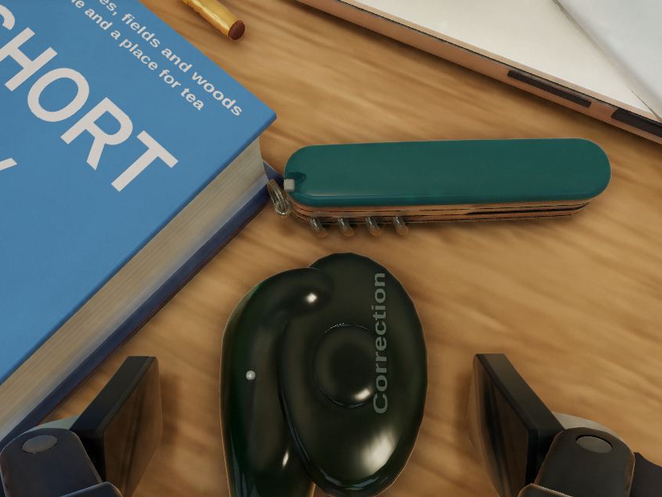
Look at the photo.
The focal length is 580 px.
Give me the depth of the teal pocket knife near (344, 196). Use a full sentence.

The estimated depth of the teal pocket knife near (344, 196) from the camera is 0.153 m.

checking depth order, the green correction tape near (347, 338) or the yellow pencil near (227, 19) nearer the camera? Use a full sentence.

Between the green correction tape near (347, 338) and the yellow pencil near (227, 19), the one more in the foreground is the green correction tape.

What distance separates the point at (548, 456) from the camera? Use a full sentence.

From the lens, the point at (548, 456) is about 0.091 m away.

